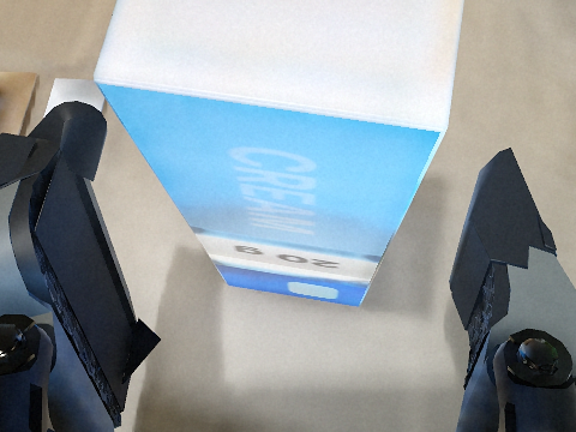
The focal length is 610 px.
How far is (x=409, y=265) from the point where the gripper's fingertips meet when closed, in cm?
6.0

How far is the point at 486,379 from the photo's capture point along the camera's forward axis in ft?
0.284

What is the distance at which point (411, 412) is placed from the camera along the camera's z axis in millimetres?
164

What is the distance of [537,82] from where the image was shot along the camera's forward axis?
191 mm

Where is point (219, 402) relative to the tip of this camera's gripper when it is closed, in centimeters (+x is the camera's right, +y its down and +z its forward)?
(-2.0, 6.0, 3.5)

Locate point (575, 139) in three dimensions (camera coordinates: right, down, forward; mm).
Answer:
(87, -23, 185)

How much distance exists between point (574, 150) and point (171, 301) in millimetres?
128

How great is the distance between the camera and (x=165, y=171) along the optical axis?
9.0cm

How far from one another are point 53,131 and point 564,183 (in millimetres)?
146

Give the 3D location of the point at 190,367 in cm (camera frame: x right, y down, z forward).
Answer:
(-2.7, 4.2, 16.9)

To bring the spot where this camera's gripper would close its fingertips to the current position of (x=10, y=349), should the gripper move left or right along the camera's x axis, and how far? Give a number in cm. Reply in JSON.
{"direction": "left", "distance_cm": 3.5}

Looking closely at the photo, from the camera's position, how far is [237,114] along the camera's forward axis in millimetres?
68

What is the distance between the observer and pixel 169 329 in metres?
0.173

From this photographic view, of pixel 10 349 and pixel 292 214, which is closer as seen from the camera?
pixel 10 349

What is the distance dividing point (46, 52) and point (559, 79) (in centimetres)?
16.4

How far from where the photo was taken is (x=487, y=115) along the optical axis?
7.40 inches

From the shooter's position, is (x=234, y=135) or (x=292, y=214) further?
(x=292, y=214)

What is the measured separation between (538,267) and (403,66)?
0.176 feet

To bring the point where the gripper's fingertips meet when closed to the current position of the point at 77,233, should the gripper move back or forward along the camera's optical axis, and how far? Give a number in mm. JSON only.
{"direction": "back", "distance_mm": 31}

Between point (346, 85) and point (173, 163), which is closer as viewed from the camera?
point (346, 85)

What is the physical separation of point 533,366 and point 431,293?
94 millimetres

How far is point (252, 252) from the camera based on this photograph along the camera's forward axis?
130 millimetres

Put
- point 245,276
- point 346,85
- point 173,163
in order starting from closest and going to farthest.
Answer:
1. point 346,85
2. point 173,163
3. point 245,276

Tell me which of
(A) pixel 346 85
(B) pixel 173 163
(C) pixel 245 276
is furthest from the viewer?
(C) pixel 245 276

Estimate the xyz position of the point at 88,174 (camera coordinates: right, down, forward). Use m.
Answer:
(-0.033, -0.007, 0.101)

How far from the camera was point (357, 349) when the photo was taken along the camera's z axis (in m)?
0.169
